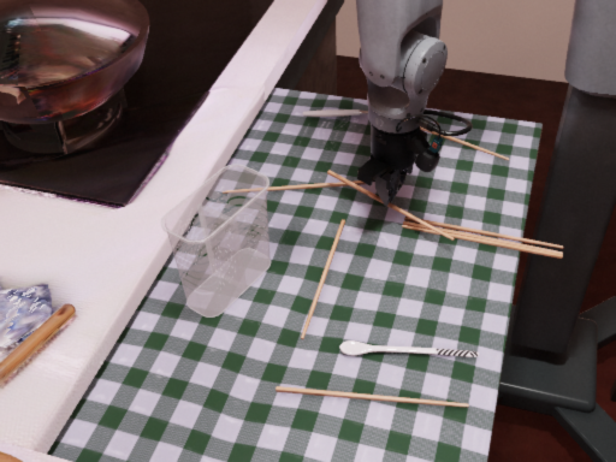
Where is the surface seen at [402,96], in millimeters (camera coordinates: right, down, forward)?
(130, -184, 998)

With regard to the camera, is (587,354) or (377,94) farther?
(587,354)

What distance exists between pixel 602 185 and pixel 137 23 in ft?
2.754

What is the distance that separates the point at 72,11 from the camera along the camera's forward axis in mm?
1141

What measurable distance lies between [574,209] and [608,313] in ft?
1.868

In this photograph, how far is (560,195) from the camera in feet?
4.304

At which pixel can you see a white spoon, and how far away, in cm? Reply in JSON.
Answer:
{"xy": [351, 348], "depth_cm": 96.9}

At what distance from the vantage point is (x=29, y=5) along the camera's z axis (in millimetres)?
1143

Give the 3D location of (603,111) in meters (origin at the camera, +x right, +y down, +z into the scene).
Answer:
(0.478, -0.194, 1.176)

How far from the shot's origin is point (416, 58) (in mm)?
908

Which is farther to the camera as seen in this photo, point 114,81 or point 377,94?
point 114,81

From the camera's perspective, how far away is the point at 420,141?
1017 millimetres

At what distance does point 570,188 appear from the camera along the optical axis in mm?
1294

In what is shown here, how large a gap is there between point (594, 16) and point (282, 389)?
2.295ft

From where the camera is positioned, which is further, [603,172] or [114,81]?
[603,172]

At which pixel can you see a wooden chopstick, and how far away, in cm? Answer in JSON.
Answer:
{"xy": [327, 392], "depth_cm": 91.8}

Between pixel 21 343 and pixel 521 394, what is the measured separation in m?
1.107

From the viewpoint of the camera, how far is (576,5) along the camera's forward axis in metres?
1.088

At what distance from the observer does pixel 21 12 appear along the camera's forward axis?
1.130 m

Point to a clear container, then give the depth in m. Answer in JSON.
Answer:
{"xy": [229, 243], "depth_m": 0.998}
